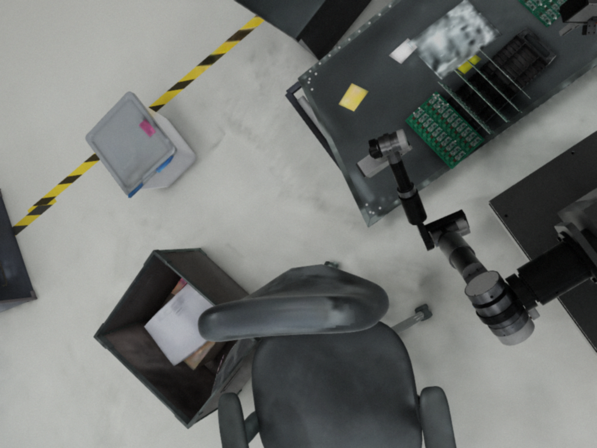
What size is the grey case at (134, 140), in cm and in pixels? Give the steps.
True size: about 37.0 cm
Edges: (110, 110), (169, 185)
Apparent size = sqrt((169 - 110)^2 + (185 - 110)^2) = 95 px
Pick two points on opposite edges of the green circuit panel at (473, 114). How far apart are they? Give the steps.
True size: about 21.7 cm
Edges: (442, 83), (493, 134)
Apparent size = sqrt((493 - 442)^2 + (134 - 83)^2) = 72 px
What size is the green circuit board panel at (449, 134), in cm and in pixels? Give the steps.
True size: about 21.8 cm
Edges: (421, 105), (468, 154)
Apparent size = sqrt((468 - 421)^2 + (154 - 105)^2) = 68 px
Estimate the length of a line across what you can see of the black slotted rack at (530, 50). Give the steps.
True size: about 14.2 cm
Edges: (508, 41), (540, 73)
Apparent size = sqrt((540 - 508)^2 + (73 - 41)^2) = 45 px
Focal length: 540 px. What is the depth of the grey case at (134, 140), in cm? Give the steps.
Distance = focal length * true size / apparent size = 540 * 37.0 / 95 = 210.3 cm
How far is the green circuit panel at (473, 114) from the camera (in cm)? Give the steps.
Distance = focal length * true size / apparent size = 540 * 21.7 / 72 = 162.8 cm
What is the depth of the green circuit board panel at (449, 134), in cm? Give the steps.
Distance = focal length * true size / apparent size = 540 * 21.8 / 68 = 173.1 cm
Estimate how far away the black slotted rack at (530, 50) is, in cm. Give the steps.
Distance = focal length * true size / apparent size = 540 * 14.2 / 45 = 170.4 cm
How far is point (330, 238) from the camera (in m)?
2.03
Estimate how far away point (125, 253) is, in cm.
227.9
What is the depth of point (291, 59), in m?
2.08
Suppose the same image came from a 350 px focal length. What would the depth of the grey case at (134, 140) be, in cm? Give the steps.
Distance = focal length * true size / apparent size = 350 * 37.0 / 95 = 136.3 cm
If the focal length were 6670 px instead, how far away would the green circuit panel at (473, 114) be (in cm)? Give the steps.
Distance = focal length * true size / apparent size = 6670 * 21.7 / 72 = 2010.3 cm
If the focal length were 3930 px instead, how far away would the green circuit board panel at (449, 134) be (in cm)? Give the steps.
Distance = focal length * true size / apparent size = 3930 * 21.8 / 68 = 1259.9 cm
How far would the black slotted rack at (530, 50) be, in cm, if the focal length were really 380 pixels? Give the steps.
Distance = focal length * true size / apparent size = 380 * 14.2 / 45 = 119.9 cm
